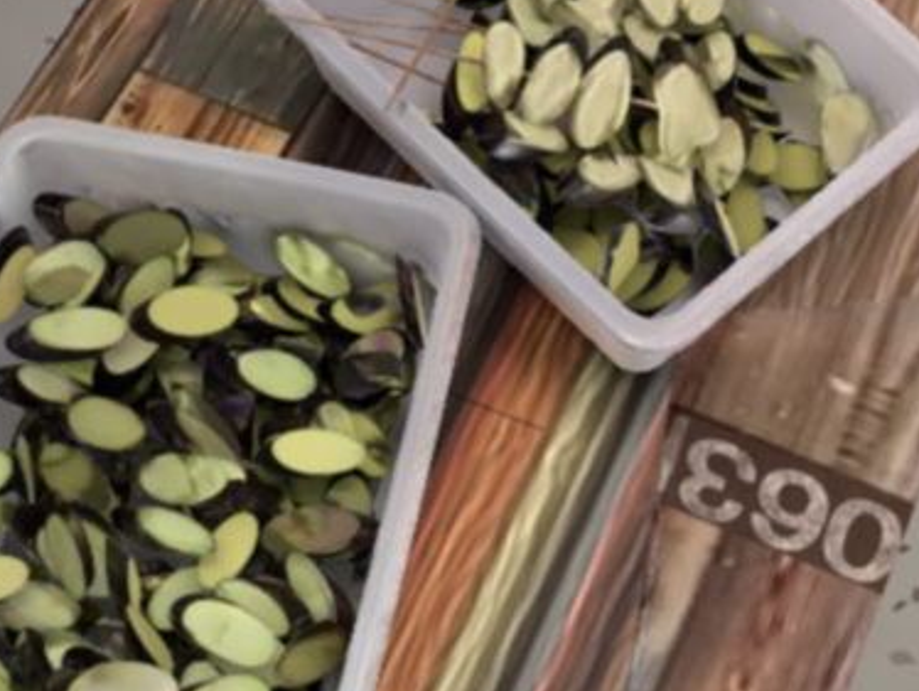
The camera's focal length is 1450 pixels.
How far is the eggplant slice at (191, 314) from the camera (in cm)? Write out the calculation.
Real size ≈ 5.1 cm
Opposite edges: (130, 314), (237, 314)
Size in the image = 237 - 130 = 107 px
Distance from the camera = focal length × real size / size in the image = 1450 × 5.1 / 107 = 69.1 cm
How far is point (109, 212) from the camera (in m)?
0.754
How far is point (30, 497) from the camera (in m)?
0.704
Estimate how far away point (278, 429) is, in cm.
73.3
